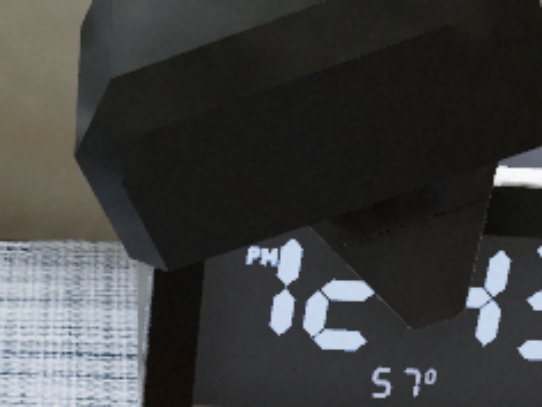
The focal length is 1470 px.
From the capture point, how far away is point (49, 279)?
1.327 feet

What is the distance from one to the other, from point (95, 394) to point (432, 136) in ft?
0.665

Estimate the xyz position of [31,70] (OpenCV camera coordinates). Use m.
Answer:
(-0.077, -0.043, 0.468)

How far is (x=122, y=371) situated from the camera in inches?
14.83

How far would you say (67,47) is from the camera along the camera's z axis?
1.504 feet

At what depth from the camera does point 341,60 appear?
17.6 centimetres

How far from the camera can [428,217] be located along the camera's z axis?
248 mm

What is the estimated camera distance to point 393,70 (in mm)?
177

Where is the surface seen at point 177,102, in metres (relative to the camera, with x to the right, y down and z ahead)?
(-0.011, -0.012, 0.180)

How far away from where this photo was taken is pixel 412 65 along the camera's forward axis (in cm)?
17.7

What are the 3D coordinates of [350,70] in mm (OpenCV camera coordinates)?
(10, -16, 177)

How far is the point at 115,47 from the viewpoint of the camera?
7.36 inches

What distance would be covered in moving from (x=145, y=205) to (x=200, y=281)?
0.086 meters

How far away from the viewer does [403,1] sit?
17.5 cm
